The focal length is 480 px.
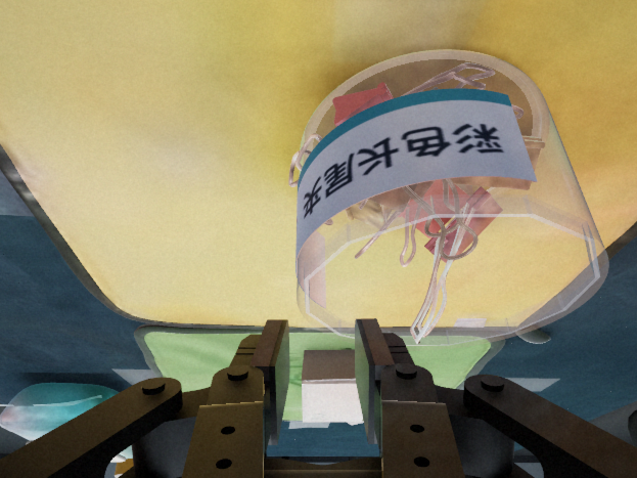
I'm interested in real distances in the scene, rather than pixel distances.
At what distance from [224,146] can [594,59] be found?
0.132m

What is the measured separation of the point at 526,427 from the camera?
0.091 metres

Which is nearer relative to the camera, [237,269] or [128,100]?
[128,100]

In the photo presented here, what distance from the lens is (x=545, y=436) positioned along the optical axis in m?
0.088

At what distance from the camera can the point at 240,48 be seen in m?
0.150

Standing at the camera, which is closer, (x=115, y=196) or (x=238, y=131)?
(x=238, y=131)

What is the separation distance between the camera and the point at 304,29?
14.4cm

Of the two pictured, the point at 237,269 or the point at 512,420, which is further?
the point at 237,269

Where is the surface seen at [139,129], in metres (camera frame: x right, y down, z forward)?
(-0.067, -0.041, 0.178)

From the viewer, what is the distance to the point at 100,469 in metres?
0.088

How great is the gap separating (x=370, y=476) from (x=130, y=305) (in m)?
0.259

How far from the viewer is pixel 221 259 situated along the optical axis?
0.844ft

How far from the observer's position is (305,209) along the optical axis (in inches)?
5.87

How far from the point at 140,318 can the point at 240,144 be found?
0.186m

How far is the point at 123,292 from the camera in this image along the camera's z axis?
289 mm

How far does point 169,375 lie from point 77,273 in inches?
7.36

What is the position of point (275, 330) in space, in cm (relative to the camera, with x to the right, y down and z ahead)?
(-1.3, 2.8, 14.4)
